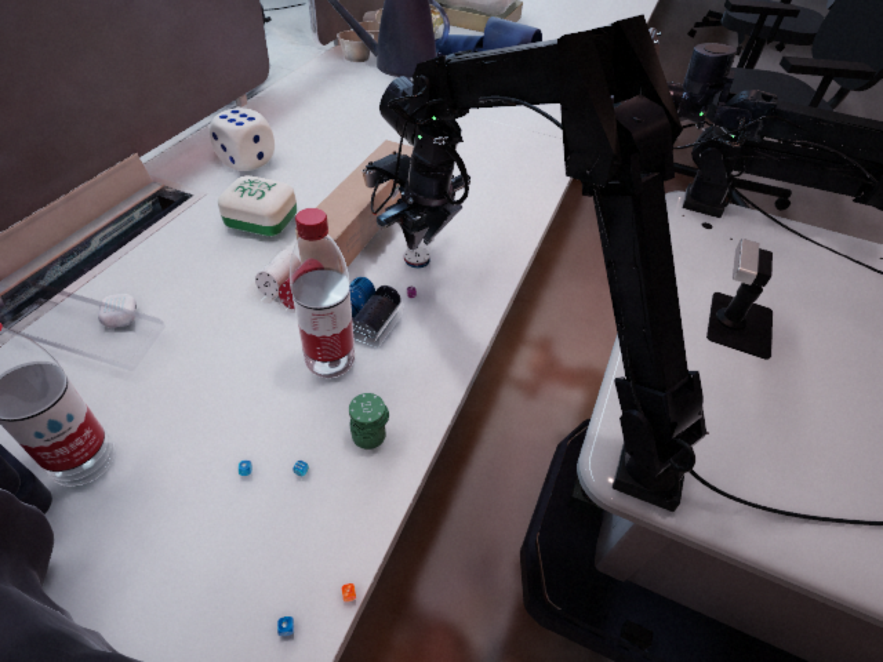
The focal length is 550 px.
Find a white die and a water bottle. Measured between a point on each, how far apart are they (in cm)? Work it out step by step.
White die: pixel (236, 144), depth ≈ 93.2 cm
Water bottle: pixel (48, 419), depth ≈ 48.5 cm
Gap across the image ≈ 39.8 cm
Depth gap = 93.2 - 48.5 = 44.7 cm
Straight-line distance = sqrt(gap across the image^2 + depth gap^2) = sqrt(39.8^2 + 44.7^2) = 59.9 cm
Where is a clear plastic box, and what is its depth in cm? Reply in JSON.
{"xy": [374, 337], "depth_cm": 70.3}
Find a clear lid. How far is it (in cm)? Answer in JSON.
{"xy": [93, 333], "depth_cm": 66.9}
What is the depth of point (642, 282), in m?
0.470
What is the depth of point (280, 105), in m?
1.168
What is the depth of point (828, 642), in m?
0.971
